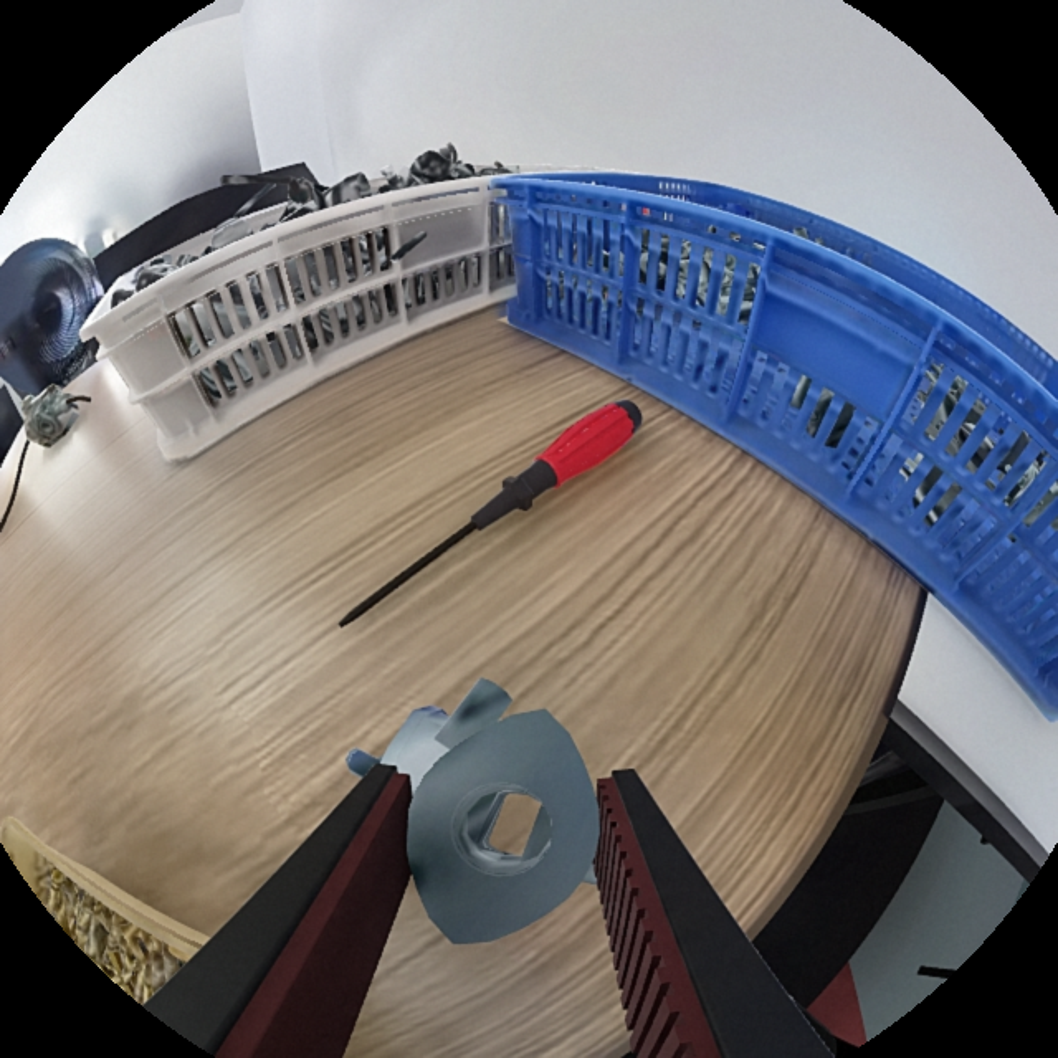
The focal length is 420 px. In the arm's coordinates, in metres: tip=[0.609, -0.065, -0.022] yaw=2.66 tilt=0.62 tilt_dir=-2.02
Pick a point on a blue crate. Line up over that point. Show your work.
Blue crate: at (883, 352)
Where the gripper would land: (519, 821)
Offset right in the image ≈ 0.182 m
Offset up in the image ≈ 0.162 m
Image right, in the arm's axes = (cos(yaw), sin(yaw)) = (cos(2.66), sin(2.66)) = (-0.886, 0.463)
Image up, in the arm's axes = (-sin(yaw), cos(yaw)) = (-0.463, -0.886)
Move = offset right * image right + offset up * image up = 0.182 * (-0.886, 0.463) + 0.162 * (-0.463, -0.886) = (-0.236, -0.059) m
New position = tip + move = (0.609, -0.065) + (-0.236, -0.059) = (0.373, -0.124) m
Length of the move = sqrt((-0.236)^2 + (-0.059)^2) = 0.243 m
Lined up already (within 0.02 m)? 0.243 >= 0.02, so no
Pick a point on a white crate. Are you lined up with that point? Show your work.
White crate: at (181, 410)
Where the gripper would land: (519, 821)
Offset right in the image ≈ -0.270 m
Offset up in the image ≈ 0.228 m
Image right, in the arm's axes = (cos(yaw), sin(yaw)) = (cos(2.66), sin(2.66)) = (-0.886, 0.463)
Image up, in the arm's axes = (-sin(yaw), cos(yaw)) = (-0.463, -0.886)
Move = offset right * image right + offset up * image up = -0.270 * (-0.886, 0.463) + 0.228 * (-0.463, -0.886) = (0.134, -0.327) m
New position = tip + move = (0.609, -0.065) + (0.134, -0.327) = (0.743, -0.392) m
Length of the move = sqrt(0.134^2 + (-0.327)^2) = 0.353 m
Lined up (within 0.02 m)? 0.353 >= 0.02, so no
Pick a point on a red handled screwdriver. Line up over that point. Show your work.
Red handled screwdriver: at (587, 443)
Where the gripper would land: (519, 821)
Offset right in the image ≈ 0.034 m
Offset up in the image ≈ 0.174 m
Image right, in the arm's axes = (cos(yaw), sin(yaw)) = (cos(2.66), sin(2.66)) = (-0.886, 0.463)
Image up, in the arm's axes = (-sin(yaw), cos(yaw)) = (-0.463, -0.886)
Move = offset right * image right + offset up * image up = 0.034 * (-0.886, 0.463) + 0.174 * (-0.463, -0.886) = (-0.111, -0.138) m
New position = tip + move = (0.609, -0.065) + (-0.111, -0.138) = (0.498, -0.203) m
Length of the move = sqrt((-0.111)^2 + (-0.138)^2) = 0.177 m
Lined up already (within 0.02 m)? 0.177 >= 0.02, so no
